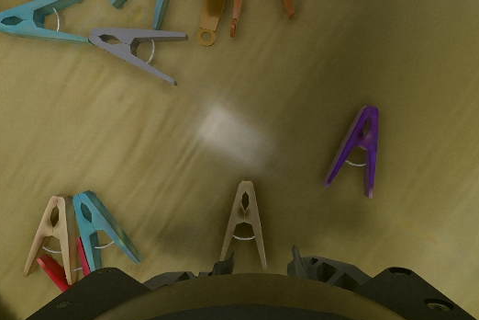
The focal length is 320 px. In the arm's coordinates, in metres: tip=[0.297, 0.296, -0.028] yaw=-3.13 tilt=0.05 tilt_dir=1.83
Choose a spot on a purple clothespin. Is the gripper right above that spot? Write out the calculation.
Purple clothespin: at (370, 162)
Spot straight below the gripper: (256, 228)
Gap right in the image ≈ 0.068 m
Gap up in the image ≈ 0.040 m
Image right, in the arm's axes = (cos(yaw), sin(yaw)) = (cos(-3.13), sin(-3.13)) = (-1.000, -0.012)
Image up, in the arm's axes = (-sin(yaw), cos(yaw)) = (0.012, -1.000)
Move = gap right × image right + gap up × image up = 0.068 × (-1.000, -0.012) + 0.040 × (0.012, -1.000) = (-0.068, -0.041) m
Goal = tip + move = (0.297, 0.296) + (-0.068, -0.041) = (0.229, 0.255) m
Distance to move = √((-0.068)² + (-0.041)²) = 0.079 m
Lined up (within 0.02 m)? 0.079 ≥ 0.02, so no
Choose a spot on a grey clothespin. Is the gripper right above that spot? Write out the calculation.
Grey clothespin: at (99, 37)
Spot straight below the gripper: (256, 228)
Gap right in the image ≈ -0.092 m
Gap up in the image ≈ 0.113 m
Image right, in the arm's axes = (cos(yaw), sin(yaw)) = (cos(-3.13), sin(-3.13)) = (-1.000, -0.012)
Image up, in the arm's axes = (-sin(yaw), cos(yaw)) = (0.012, -1.000)
Move = gap right × image right + gap up × image up = -0.092 × (-1.000, -0.012) + 0.113 × (0.012, -1.000) = (0.093, -0.112) m
Goal = tip + move = (0.297, 0.296) + (0.093, -0.112) = (0.390, 0.184) m
Distance to move = √(0.093² + (-0.112)²) = 0.146 m
Lined up (within 0.02 m)? 0.146 ≥ 0.02, so no
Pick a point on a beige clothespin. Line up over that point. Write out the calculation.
Beige clothespin: at (63, 230)
Spot straight below the gripper: (256, 228)
Gap right in the image ≈ -0.117 m
Gap up in the image ≈ -0.002 m
Image right, in the arm's axes = (cos(yaw), sin(yaw)) = (cos(-3.13), sin(-3.13)) = (-1.000, -0.012)
Image up, in the arm's axes = (-sin(yaw), cos(yaw)) = (0.012, -1.000)
Move = gap right × image right + gap up × image up = -0.117 × (-1.000, -0.012) + (-0.002) × (0.012, -1.000) = (0.117, 0.003) m
Goal = tip + move = (0.297, 0.296) + (0.117, 0.003) = (0.414, 0.299) m
Distance to move = √(0.117² + 0.003²) = 0.117 m
Lined up already (within 0.02 m)? 0.117 ≥ 0.02, so no
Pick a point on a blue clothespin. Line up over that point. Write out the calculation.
Blue clothespin: at (89, 205)
Spot straight below the gripper: (256, 228)
Gap right in the image ≈ -0.101 m
Gap up in the image ≈ 0.014 m
Image right, in the arm's axes = (cos(yaw), sin(yaw)) = (cos(-3.13), sin(-3.13)) = (-1.000, -0.012)
Image up, in the arm's axes = (-sin(yaw), cos(yaw)) = (0.012, -1.000)
Move = gap right × image right + gap up × image up = -0.101 × (-1.000, -0.012) + 0.014 × (0.012, -1.000) = (0.101, -0.013) m
Goal = tip + move = (0.297, 0.296) + (0.101, -0.013) = (0.398, 0.283) m
Distance to move = √(0.101² + (-0.013)²) = 0.102 m
Lined up already (within 0.02 m)? 0.102 ≥ 0.02, so no
